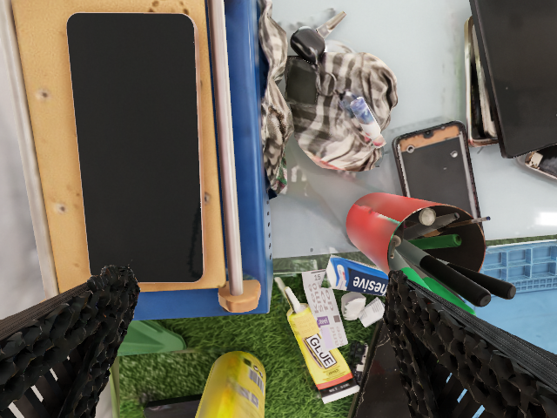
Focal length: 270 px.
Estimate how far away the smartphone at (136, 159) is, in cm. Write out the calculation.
True span ≈ 15.9 cm
Endpoints: (131, 12), (141, 282)
Span in the image = sqrt((141 - 131)^2 + (282 - 12)^2) = 270 px
Depth = focal length * true span / span in the image = 270 * 15.9 / 270 = 15.9 cm
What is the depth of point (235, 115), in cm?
19.3
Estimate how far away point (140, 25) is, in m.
0.152
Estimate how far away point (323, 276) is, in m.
0.295
